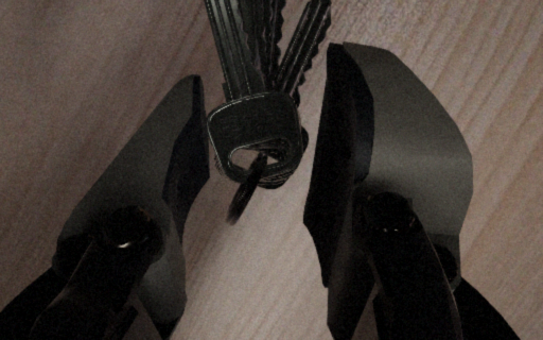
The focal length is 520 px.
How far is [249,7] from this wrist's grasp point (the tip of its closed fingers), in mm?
20

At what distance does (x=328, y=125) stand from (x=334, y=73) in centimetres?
1.6

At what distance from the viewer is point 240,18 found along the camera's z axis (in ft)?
0.416

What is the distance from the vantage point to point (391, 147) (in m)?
0.082

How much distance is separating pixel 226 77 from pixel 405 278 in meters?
0.073

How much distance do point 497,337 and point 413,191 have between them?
0.028m

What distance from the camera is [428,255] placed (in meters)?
0.074

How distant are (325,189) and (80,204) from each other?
54mm

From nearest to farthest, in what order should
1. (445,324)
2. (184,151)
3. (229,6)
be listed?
(445,324) → (184,151) → (229,6)

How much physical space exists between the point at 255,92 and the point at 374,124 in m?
0.051

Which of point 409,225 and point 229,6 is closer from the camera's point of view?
point 409,225

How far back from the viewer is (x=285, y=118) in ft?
0.419

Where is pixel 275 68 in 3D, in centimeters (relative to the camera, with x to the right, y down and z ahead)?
(0.1, -2.6, 13.5)

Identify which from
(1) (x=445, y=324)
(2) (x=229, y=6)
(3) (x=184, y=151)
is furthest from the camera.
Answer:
(2) (x=229, y=6)

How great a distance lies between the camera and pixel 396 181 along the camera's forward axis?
84 millimetres

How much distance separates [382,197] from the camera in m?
0.080

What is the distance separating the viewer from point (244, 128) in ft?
0.421

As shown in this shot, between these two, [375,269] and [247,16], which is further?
[247,16]

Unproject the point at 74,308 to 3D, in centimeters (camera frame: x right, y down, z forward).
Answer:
(-2.6, 1.9, 6.9)

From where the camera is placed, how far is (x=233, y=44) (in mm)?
127

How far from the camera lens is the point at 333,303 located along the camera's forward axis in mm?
102

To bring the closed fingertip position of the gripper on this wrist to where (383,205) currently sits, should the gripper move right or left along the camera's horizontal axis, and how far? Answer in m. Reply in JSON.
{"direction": "right", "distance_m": 0.020}

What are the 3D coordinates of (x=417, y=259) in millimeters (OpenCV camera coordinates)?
(21, 13, 73)

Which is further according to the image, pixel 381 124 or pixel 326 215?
pixel 326 215

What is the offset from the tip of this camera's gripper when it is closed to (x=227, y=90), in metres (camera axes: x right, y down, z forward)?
(-0.008, 0.001, 0.000)

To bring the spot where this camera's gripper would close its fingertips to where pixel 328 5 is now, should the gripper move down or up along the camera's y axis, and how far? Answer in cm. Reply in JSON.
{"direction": "up", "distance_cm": 2.1}
